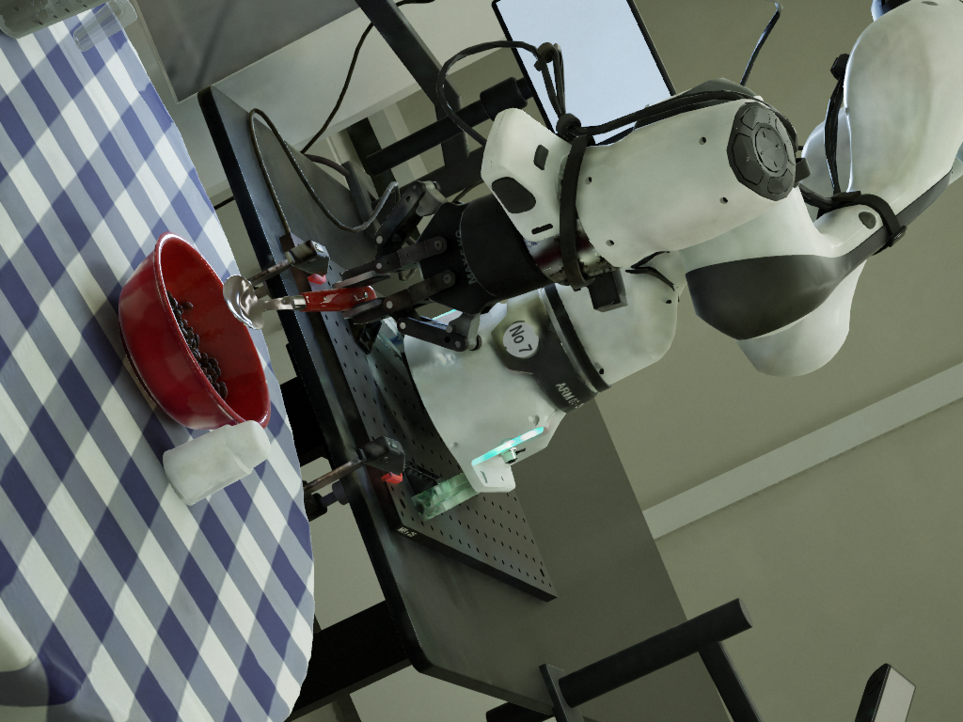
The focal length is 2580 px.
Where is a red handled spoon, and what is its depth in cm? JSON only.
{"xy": [238, 304], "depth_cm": 179.1}
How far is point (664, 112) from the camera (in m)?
1.779
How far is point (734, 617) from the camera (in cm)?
249.7
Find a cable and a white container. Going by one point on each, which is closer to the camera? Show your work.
Cable: at (269, 121), depth ~ 246.7 cm
White container: at (220, 447), depth ~ 184.1 cm
Compare the depths: 184.1 < 246.7
Closer: white container
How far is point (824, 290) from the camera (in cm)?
181.6
